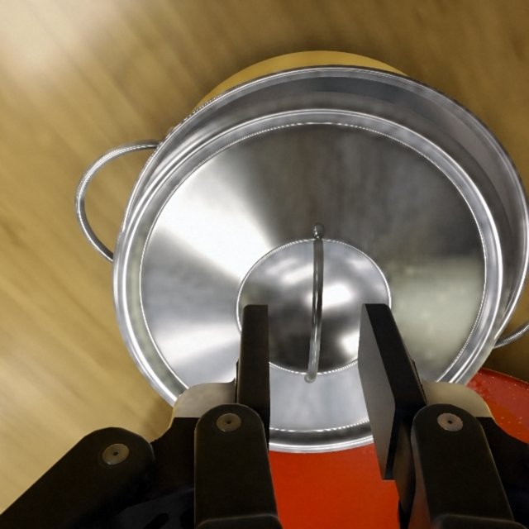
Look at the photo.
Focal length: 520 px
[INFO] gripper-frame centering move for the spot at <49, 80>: left 0.089 m, then up 0.052 m
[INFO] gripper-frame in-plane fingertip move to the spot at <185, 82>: left 0.041 m, then up 0.051 m
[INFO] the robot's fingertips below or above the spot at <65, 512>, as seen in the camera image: above
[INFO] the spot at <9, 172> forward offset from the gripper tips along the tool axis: 0.083 m
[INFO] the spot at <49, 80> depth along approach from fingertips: 0.082 m
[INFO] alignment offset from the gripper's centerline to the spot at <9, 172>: left 0.112 m, then up 0.018 m
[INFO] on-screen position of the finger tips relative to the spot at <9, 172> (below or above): below
